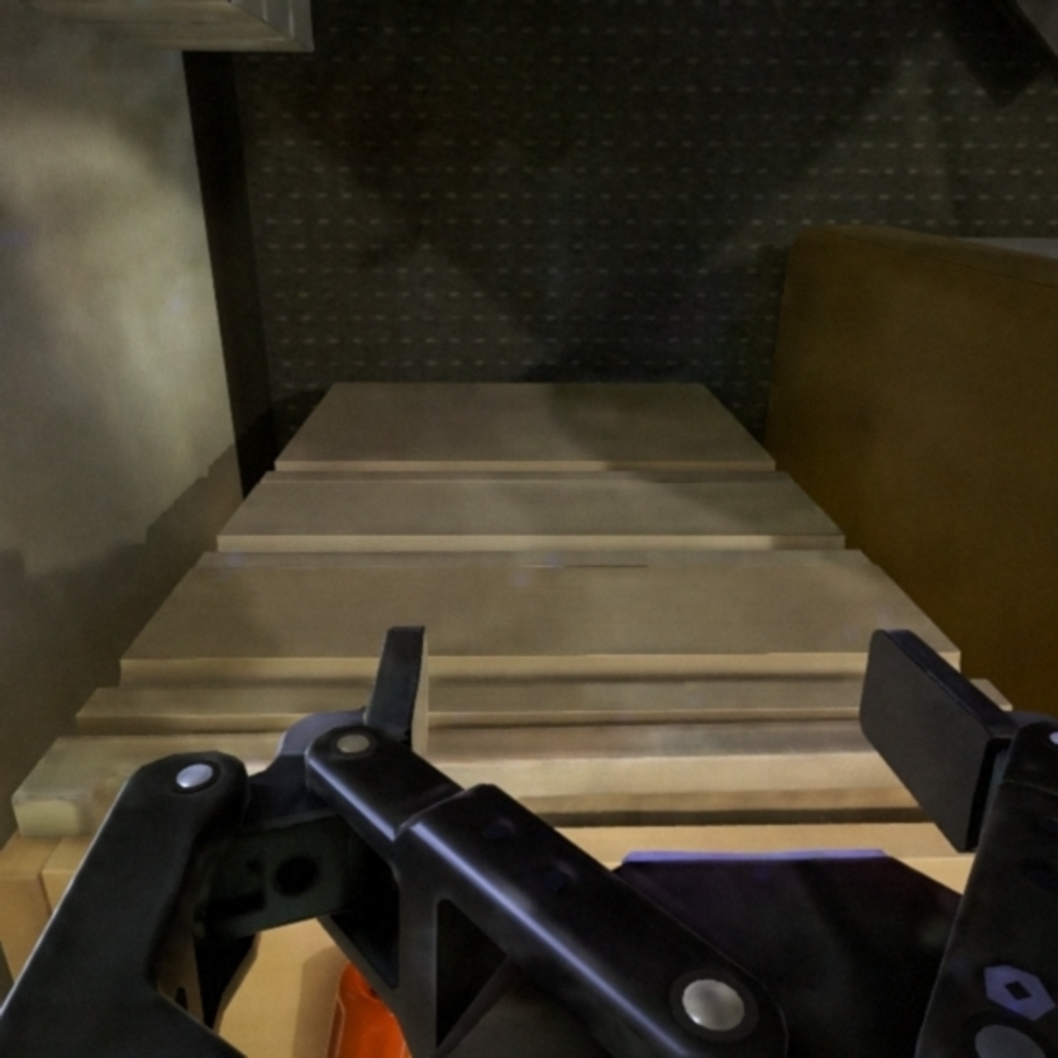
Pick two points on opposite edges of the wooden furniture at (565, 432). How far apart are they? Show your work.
Physical size ≈ 38.2 cm
Endpoints: (297, 432), (748, 432)
Size in the image = 748 − 297 = 451 px
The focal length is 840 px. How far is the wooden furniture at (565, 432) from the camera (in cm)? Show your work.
Distance from the camera = focal length × physical size / size in the image = 840 × 38.2 / 451 = 71.1 cm
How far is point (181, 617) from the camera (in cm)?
41.2
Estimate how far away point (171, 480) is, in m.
0.694
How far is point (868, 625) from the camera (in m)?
0.411
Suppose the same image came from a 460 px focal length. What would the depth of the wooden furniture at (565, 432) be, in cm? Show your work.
Distance from the camera = focal length × physical size / size in the image = 460 × 38.2 / 451 = 39.0 cm
